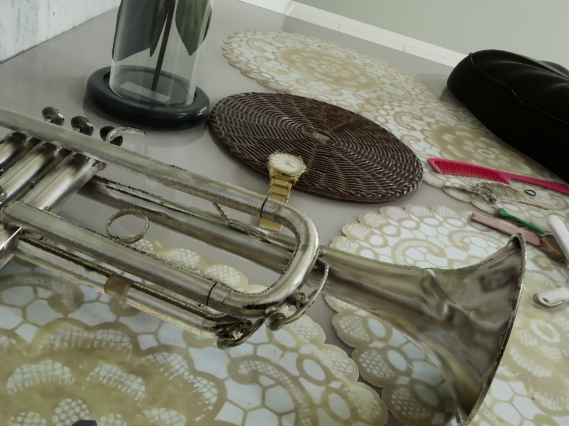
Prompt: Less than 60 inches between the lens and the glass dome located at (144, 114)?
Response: yep

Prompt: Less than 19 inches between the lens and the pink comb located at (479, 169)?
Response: nope

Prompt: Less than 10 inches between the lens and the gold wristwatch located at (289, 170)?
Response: nope

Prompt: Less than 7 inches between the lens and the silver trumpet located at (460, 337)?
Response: nope

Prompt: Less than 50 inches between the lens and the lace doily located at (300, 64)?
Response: yep

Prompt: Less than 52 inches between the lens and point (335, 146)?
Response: yep

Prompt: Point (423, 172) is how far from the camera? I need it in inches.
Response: 26.5 inches

